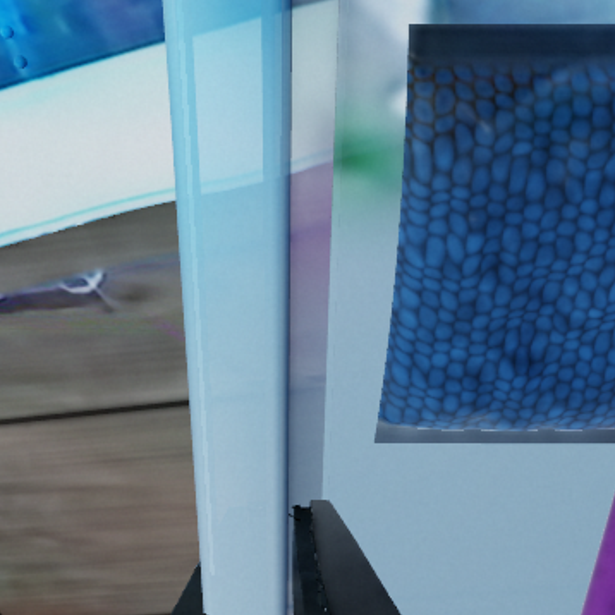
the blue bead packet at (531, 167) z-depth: 9.8 centimeters.
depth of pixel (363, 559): 7.9 centimeters.
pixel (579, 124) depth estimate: 9.6 centimeters.
